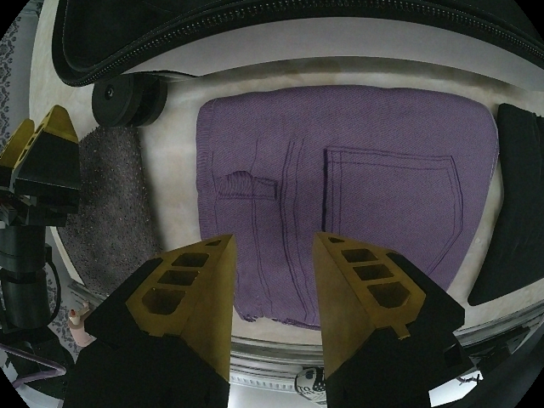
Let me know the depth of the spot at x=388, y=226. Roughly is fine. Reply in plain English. 15 centimeters from the camera.
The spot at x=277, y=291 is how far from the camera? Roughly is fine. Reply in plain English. It's about 19 centimeters away.
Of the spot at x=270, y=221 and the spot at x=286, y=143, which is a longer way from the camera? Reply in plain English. The spot at x=270, y=221, I'd say.
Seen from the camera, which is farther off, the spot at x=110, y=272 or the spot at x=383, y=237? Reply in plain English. I think the spot at x=110, y=272.
